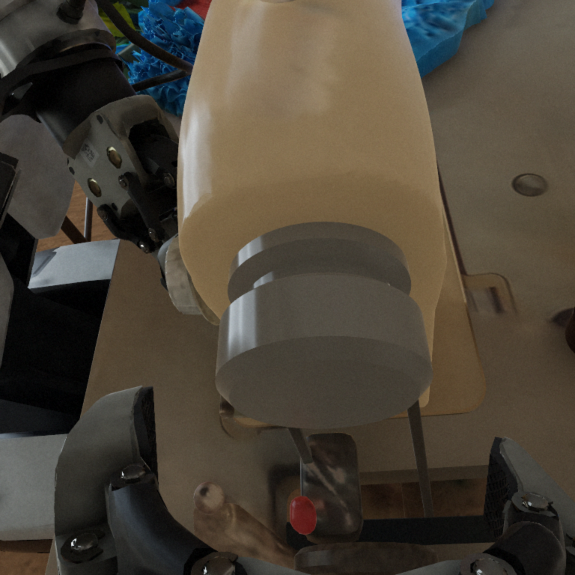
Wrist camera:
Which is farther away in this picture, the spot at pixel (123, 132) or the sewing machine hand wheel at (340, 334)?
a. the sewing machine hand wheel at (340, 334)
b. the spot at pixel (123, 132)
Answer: b.
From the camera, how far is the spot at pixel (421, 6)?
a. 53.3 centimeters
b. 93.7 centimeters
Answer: a.
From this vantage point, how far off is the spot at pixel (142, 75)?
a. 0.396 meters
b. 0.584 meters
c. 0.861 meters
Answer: b.
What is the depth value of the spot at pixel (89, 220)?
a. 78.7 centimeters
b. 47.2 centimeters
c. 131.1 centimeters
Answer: c.
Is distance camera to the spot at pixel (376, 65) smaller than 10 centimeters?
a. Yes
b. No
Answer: b.
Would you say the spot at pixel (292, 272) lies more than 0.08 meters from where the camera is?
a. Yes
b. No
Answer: a.
